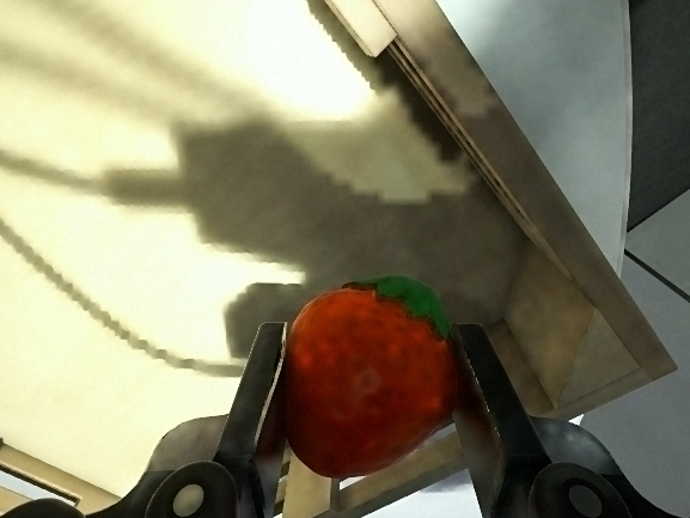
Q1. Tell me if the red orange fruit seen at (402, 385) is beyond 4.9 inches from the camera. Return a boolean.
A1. false

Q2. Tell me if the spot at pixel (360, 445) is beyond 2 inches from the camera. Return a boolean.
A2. true

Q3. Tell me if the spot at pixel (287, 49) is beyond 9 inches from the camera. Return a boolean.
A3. false

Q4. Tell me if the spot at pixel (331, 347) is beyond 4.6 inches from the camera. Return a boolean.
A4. false

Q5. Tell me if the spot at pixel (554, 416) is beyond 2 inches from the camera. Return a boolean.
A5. true

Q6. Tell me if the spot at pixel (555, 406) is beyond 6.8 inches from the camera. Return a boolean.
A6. false

